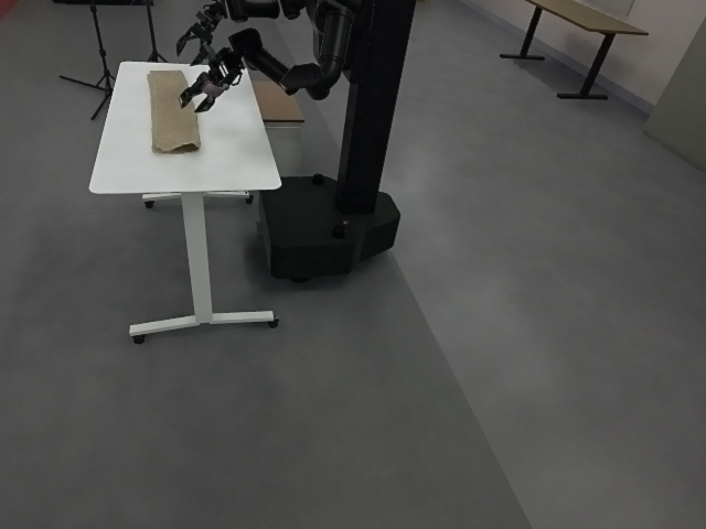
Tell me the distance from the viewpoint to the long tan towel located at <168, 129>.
about 1.80m
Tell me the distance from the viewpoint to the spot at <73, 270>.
about 2.27m
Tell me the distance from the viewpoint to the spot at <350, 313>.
about 2.29m
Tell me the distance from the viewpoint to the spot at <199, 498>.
about 1.56m
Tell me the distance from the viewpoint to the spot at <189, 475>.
about 1.62m
